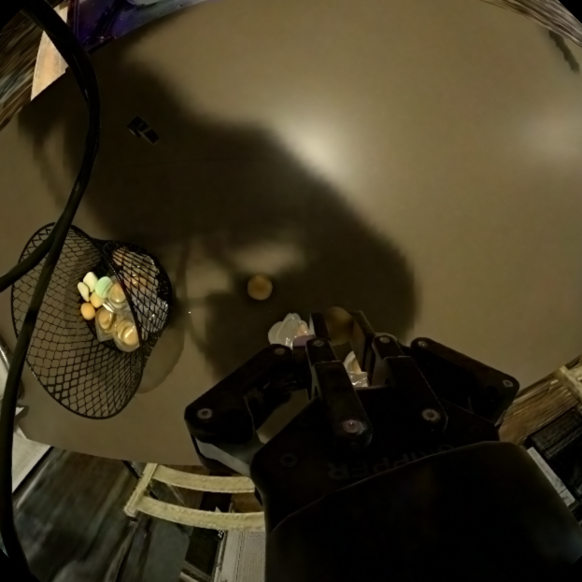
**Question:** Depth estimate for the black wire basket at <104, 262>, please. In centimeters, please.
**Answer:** 26.4 cm.

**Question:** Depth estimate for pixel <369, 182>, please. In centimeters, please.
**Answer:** 24.5 cm.

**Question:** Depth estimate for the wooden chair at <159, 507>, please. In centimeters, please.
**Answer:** 42.8 cm.

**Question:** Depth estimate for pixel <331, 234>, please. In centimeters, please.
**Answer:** 26.0 cm.

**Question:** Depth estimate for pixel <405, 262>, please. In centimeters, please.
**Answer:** 26.7 cm.

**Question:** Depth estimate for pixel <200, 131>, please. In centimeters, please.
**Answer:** 23.1 cm.

